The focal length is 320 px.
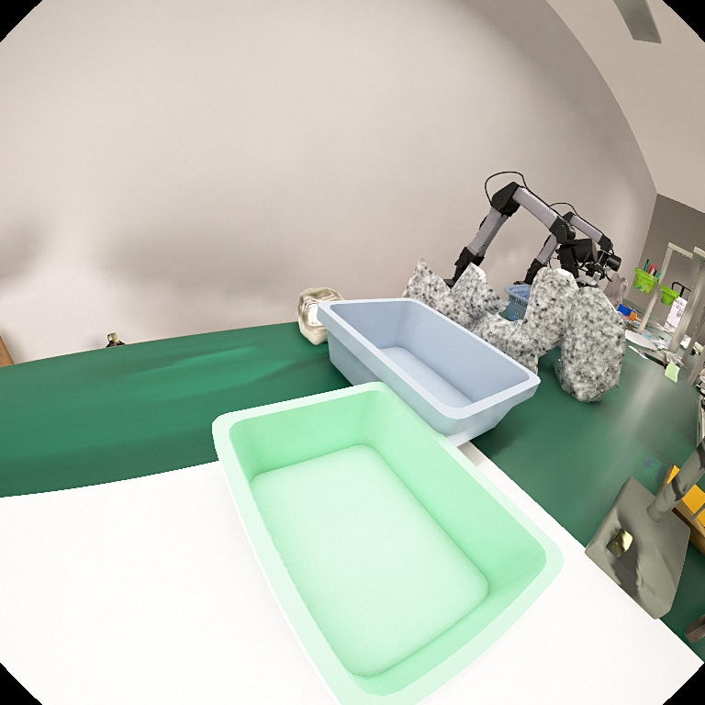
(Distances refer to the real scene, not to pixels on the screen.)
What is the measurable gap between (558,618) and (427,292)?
608 mm

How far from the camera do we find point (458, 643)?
5.96 inches

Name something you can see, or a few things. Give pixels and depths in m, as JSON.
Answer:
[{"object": "blue bin", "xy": [442, 368], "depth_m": 0.584}, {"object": "green bin", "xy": [408, 611], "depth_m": 0.223}]

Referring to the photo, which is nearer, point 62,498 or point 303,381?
point 62,498

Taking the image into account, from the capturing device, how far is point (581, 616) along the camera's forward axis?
7.91 inches

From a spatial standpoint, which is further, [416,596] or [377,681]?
[416,596]

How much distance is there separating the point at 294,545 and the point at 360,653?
0.12m

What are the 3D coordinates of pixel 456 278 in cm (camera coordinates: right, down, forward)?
(40.8, -28.9, 120.0)

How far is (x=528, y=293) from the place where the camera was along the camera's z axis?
3.406 ft

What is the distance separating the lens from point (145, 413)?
38.5 cm

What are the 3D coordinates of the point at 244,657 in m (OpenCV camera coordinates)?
(-0.087, 0.245, 0.167)

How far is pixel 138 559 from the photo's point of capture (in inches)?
8.48

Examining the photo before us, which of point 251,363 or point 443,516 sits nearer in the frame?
point 443,516

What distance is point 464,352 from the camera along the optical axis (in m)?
0.55

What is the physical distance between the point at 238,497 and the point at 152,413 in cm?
24.9

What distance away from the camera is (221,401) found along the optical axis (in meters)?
0.44

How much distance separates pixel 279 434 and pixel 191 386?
0.21 metres

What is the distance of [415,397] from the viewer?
356 millimetres
